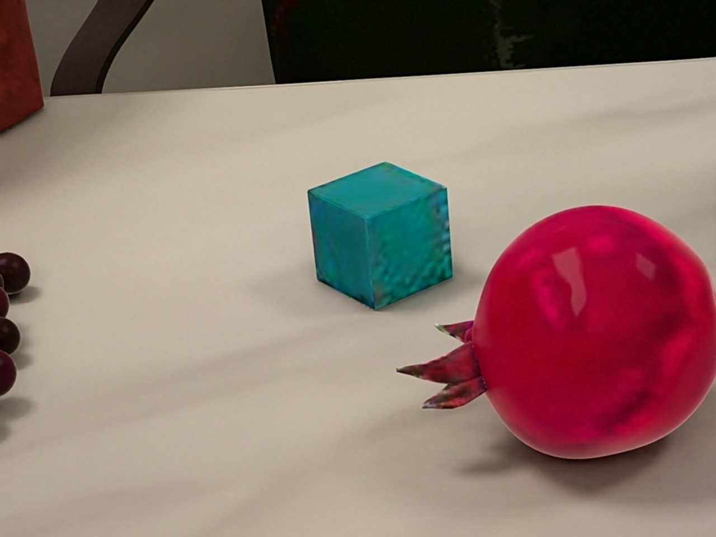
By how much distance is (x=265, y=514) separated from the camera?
1.894ft

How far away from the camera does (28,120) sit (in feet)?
3.077

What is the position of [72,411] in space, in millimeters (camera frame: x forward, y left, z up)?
(650, 104, -52)

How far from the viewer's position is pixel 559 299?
0.552 m

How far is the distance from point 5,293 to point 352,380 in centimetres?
14.6

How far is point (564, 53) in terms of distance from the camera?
1.484 meters

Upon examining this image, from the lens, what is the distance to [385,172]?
2.375ft

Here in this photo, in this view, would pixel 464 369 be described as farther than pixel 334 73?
No

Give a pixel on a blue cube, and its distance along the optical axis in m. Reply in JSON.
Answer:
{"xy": [381, 235], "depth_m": 0.692}

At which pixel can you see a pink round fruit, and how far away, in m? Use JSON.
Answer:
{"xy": [593, 353], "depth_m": 0.547}

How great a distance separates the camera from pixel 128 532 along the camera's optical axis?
575 millimetres

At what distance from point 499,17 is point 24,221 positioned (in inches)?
28.77

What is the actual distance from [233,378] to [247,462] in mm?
61

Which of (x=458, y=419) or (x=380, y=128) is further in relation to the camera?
(x=380, y=128)

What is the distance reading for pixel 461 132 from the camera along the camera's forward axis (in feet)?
2.844

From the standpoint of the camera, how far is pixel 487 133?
862 mm

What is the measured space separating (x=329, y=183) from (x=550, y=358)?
19.2 centimetres

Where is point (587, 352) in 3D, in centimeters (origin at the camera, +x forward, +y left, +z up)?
(54.8, -7.1, -2.6)

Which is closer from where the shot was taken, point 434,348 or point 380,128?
point 434,348
